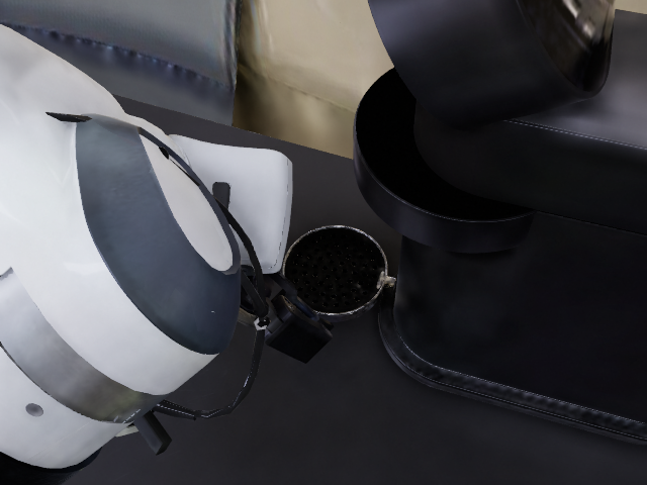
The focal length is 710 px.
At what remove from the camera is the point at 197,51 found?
882 millimetres

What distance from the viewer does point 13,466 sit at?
0.848 ft

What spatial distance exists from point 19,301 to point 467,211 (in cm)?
23.5

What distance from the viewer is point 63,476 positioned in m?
0.28

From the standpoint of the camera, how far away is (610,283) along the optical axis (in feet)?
1.37

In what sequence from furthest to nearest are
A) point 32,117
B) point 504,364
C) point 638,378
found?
1. point 504,364
2. point 638,378
3. point 32,117

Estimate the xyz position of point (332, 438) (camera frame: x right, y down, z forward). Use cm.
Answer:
(0.7, 15.3, 55.5)

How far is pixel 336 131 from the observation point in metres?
0.91

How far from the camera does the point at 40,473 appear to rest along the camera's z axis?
0.27 m

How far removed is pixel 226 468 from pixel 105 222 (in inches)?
13.75

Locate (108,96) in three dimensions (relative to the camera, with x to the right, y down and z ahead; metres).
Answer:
(-0.099, -0.067, 0.326)

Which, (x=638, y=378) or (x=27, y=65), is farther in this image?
(x=638, y=378)

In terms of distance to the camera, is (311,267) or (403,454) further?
(311,267)

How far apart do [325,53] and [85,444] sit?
0.61 meters

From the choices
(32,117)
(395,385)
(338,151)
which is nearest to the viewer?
(32,117)

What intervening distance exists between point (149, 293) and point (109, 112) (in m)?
0.11

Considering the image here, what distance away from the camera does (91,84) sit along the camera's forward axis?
316 millimetres

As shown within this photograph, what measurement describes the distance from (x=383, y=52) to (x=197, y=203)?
49.3 centimetres

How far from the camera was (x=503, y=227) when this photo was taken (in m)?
0.39

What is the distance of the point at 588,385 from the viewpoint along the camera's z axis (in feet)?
1.71

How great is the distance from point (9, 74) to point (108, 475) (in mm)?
370

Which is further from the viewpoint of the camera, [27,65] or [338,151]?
[338,151]

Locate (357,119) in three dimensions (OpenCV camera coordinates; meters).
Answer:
(0.020, -0.074, 0.428)
